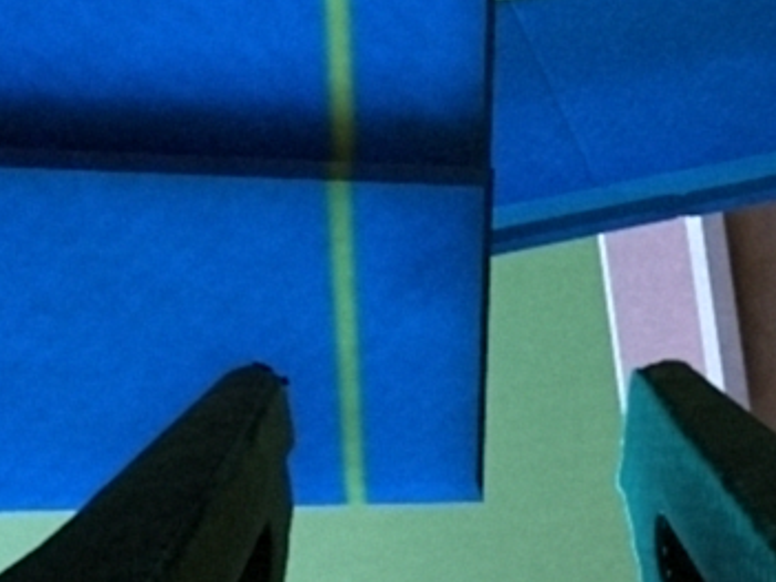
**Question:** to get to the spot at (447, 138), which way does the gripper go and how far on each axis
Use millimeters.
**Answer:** left 0, up 20 and forward 20

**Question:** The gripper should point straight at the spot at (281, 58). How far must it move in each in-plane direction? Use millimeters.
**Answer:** left 17 and up 30

